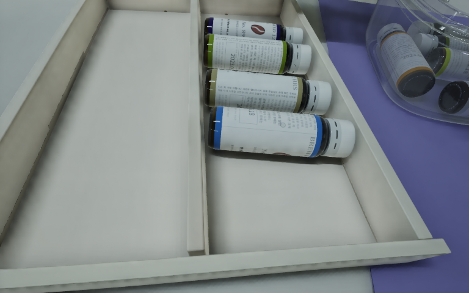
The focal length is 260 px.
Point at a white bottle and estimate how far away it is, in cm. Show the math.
Location: (302, 135)
Edge pixels: (208, 126), (329, 137)
Span in pixels = √((329 − 208)² + (137 − 126)²) = 121 px
True span ≈ 6.3 cm
Depth = focal length × true span / span in pixels = 260 × 6.3 / 121 = 13.5 cm
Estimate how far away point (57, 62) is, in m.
0.16
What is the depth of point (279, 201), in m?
0.14
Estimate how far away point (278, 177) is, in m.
0.14
